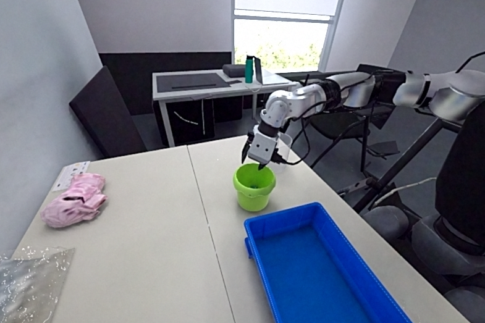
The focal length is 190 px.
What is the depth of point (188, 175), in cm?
63.4
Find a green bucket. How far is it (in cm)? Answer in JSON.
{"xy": [247, 199], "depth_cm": 49.5}
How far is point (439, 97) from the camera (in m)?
0.369
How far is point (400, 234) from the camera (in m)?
0.553
